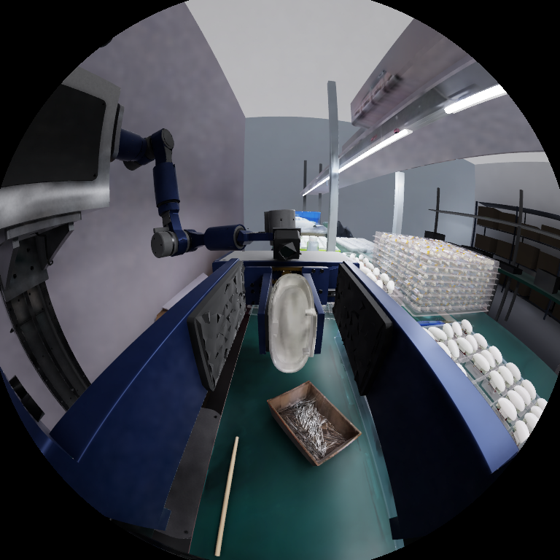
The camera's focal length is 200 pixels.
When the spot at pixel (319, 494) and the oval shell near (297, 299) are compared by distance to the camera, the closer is the oval shell near (297, 299).
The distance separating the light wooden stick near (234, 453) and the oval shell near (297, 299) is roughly 25 cm.
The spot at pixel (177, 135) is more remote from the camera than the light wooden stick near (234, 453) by 93 cm.
